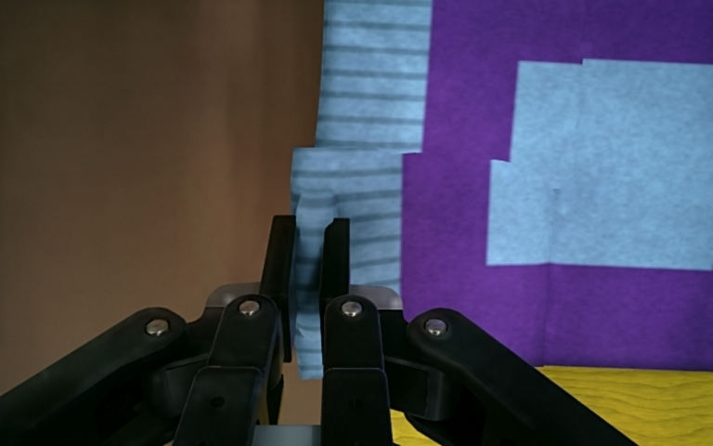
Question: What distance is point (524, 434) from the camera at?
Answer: 103mm.

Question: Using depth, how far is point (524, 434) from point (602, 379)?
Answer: Somewhere around 120mm.

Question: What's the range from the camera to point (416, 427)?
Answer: Somewhere near 131mm.

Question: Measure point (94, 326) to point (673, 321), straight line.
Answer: 249mm

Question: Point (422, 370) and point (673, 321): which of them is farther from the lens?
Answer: Point (673, 321) lies farther out.

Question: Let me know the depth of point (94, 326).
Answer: I'd estimate 280mm.

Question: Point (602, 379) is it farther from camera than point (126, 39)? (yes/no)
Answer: no

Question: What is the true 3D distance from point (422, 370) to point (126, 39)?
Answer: Around 208mm, point to point.

